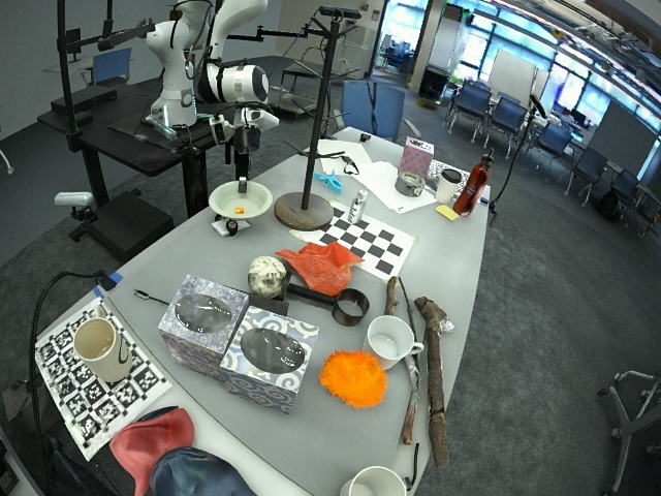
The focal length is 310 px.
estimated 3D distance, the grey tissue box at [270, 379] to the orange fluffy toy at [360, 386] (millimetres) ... 152
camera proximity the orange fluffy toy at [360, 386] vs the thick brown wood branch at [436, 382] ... orange fluffy toy
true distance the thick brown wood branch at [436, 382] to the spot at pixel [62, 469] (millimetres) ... 1236
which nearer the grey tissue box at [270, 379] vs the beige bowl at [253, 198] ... grey tissue box
